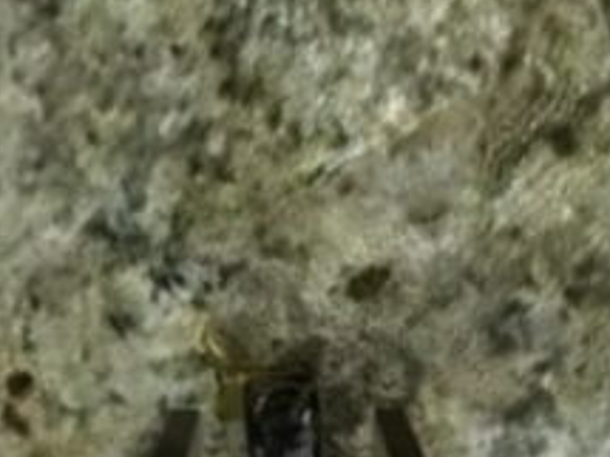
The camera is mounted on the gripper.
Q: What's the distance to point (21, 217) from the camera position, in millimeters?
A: 175 mm
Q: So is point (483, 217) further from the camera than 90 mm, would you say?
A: yes
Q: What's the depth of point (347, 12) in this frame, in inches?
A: 6.9 in
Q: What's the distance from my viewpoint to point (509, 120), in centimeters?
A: 18.0 cm
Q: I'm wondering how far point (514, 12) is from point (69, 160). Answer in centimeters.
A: 11.9 cm
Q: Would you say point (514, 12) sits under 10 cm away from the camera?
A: no
